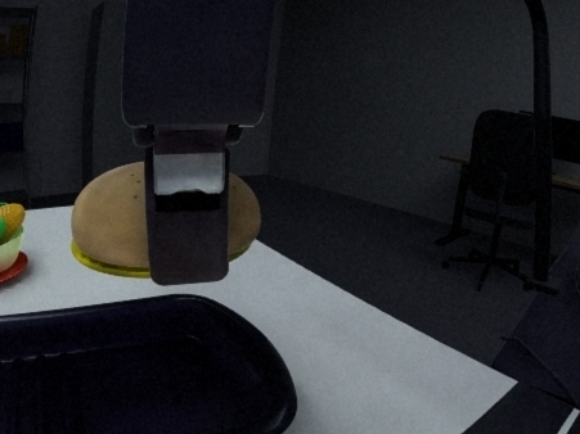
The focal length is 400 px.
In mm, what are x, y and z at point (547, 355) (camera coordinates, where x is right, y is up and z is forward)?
(246, -137, 313)

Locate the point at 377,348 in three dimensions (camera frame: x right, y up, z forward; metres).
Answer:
(0.065, -0.100, 0.285)

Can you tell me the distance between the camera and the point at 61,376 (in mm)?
212

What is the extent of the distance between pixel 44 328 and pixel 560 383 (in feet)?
1.26

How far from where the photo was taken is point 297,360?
0.27m

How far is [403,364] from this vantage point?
0.872 feet

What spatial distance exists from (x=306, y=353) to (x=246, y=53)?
9.67 inches

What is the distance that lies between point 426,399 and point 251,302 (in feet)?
0.58

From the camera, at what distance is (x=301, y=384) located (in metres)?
0.24

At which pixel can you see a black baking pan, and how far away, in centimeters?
(135, 424), 18.8 centimeters

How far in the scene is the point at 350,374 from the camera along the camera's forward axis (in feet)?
0.83

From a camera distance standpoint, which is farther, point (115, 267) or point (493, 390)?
point (493, 390)

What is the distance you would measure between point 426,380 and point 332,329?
0.296 ft

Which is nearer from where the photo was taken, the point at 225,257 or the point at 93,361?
the point at 225,257

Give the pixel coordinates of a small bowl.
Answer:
(0,256)

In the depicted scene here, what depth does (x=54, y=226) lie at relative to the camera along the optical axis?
19.18 inches

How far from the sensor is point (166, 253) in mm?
102

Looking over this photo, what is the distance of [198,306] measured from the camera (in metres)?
0.28

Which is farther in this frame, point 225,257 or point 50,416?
point 50,416
